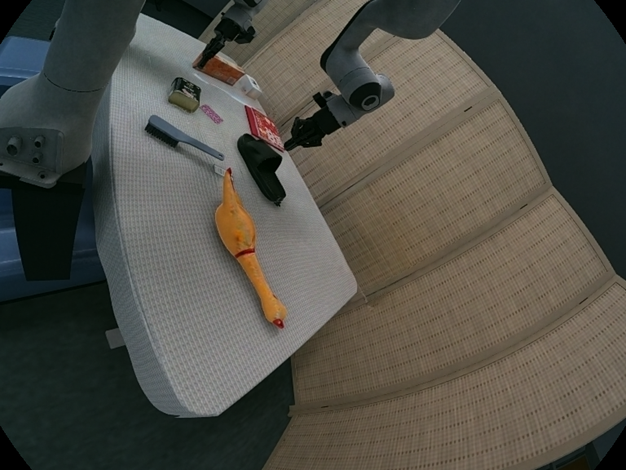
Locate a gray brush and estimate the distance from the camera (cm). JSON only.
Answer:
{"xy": [156, 130], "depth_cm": 45.5}

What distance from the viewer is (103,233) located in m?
0.35

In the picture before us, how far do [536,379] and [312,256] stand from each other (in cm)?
85.5

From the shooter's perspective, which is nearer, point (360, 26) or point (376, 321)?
point (360, 26)

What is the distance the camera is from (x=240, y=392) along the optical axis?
340 millimetres

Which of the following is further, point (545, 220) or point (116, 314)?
point (545, 220)

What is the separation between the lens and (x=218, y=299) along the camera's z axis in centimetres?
41.4

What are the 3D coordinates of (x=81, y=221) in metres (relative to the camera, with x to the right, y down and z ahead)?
(-0.721, -0.042, 0.554)

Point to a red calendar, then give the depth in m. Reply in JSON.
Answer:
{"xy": [264, 130], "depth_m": 0.948}

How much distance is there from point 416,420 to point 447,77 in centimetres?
141.9

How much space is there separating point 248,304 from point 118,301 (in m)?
0.24

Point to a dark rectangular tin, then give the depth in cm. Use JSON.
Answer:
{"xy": [187, 92], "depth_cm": 57.4}

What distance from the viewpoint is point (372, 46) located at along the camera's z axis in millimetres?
997

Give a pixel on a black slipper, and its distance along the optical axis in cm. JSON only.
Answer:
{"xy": [263, 171], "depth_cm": 75.8}

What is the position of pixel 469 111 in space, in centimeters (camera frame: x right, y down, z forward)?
(67.8, -53.7, 86.0)

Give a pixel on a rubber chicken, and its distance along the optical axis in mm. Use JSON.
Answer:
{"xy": [229, 219], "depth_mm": 463}

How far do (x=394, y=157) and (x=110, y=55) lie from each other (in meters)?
1.06

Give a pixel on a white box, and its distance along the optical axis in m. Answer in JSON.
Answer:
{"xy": [253, 90], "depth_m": 1.044}

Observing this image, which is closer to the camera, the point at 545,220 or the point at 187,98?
the point at 187,98

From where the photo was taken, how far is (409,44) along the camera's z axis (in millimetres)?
924

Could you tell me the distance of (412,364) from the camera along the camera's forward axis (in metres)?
0.92

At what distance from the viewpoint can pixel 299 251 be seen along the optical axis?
2.359 feet

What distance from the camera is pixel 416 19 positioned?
0.28 metres
